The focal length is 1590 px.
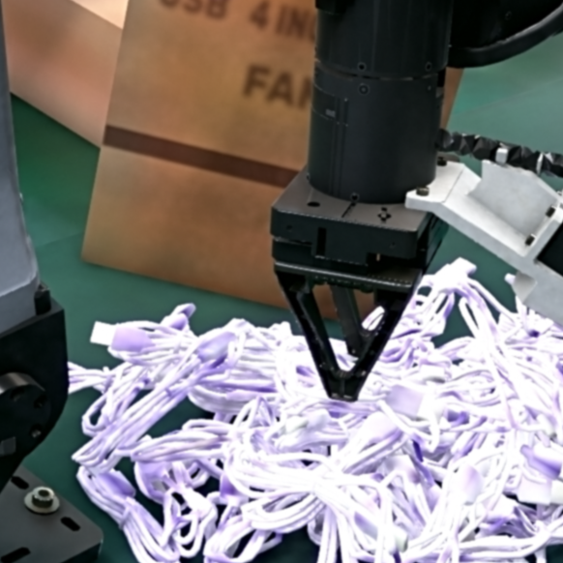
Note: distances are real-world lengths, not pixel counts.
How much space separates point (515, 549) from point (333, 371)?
0.125m

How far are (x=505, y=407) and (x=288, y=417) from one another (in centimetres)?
12.4

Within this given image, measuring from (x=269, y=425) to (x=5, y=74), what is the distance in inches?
12.03

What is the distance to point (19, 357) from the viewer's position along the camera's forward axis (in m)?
0.596

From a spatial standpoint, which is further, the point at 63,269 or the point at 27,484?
the point at 63,269

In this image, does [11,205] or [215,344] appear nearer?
[11,205]

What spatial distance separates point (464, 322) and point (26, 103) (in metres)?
0.362

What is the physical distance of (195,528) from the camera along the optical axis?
2.387 feet

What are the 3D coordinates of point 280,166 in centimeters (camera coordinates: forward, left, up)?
(91.3, 0.1, 6.6)

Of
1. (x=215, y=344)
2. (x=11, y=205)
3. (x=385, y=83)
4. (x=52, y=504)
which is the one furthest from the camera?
(x=215, y=344)

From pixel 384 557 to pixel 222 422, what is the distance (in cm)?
14.5

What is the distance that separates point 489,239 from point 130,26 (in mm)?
291

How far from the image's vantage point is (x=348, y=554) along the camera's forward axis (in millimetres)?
732

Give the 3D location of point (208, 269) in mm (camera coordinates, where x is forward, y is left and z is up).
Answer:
(950, 44, 7)

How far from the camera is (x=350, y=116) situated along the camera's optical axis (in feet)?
2.199

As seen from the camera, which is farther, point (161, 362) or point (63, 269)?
point (63, 269)

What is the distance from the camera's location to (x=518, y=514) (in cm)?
76.5

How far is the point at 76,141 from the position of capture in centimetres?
110.3

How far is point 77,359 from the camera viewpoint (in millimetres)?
864

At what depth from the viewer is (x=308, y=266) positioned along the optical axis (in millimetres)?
689

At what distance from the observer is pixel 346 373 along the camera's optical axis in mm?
724

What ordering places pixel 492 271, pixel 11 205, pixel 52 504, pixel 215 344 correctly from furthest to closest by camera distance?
pixel 492 271 → pixel 215 344 → pixel 52 504 → pixel 11 205

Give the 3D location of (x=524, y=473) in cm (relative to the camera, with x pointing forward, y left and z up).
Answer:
(79.6, -12.1, -9.6)
